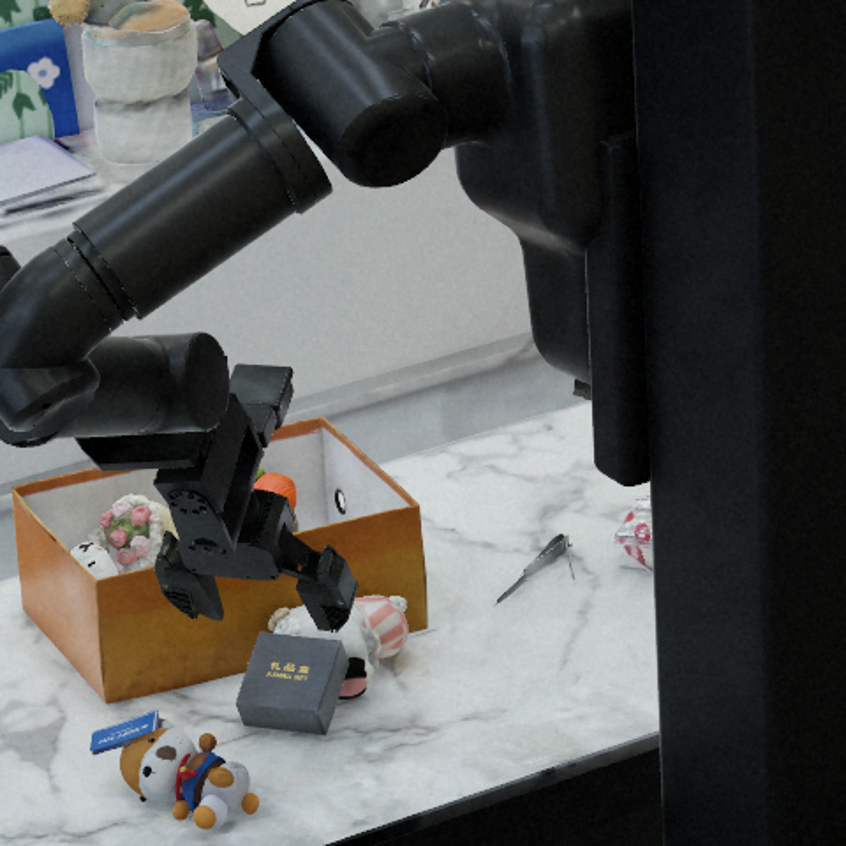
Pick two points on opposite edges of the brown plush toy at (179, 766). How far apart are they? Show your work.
Actual span ≈ 7.2 cm
Edge pixels: (149, 798), (211, 733)
Span in pixels = √((211 - 149)² + (798 - 733)²) = 90 px
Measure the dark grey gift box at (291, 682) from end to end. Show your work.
Actual span ≈ 8.1 cm
Edge pixels: (243, 677), (341, 688)
Span in pixels = √((341 - 243)² + (688 - 677)²) = 99 px
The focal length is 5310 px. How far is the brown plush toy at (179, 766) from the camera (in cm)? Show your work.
Depth = focal length · actual span / span in pixels = 5310 · 7.2 / 90 = 424.8 cm
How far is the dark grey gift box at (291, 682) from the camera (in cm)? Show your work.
Depth = focal length · actual span / span in pixels = 5310 · 8.1 / 99 = 434.5 cm
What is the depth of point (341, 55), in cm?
376.0
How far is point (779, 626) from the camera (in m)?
3.78
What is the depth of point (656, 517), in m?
3.88
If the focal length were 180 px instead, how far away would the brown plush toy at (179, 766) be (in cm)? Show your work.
Depth = focal length · actual span / span in pixels = 180 · 7.2 / 90 = 14.4 cm
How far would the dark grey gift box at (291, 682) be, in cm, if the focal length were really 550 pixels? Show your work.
Depth = focal length · actual span / span in pixels = 550 · 8.1 / 99 = 45.0 cm
